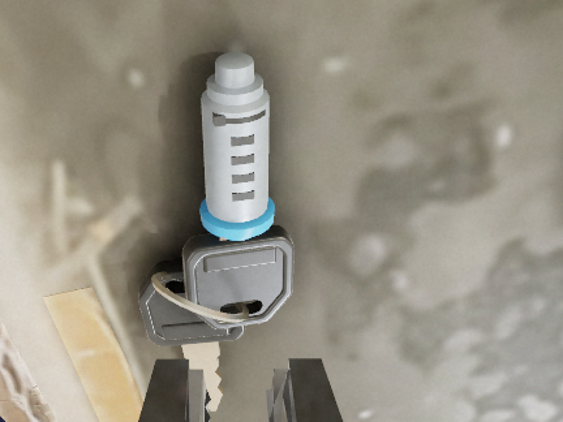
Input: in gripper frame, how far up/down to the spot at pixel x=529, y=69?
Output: It's 3.2 centimeters up.
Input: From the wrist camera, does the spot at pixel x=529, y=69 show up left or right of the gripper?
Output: My answer: right.
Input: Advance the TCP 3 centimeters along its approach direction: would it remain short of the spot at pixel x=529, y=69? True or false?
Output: True.
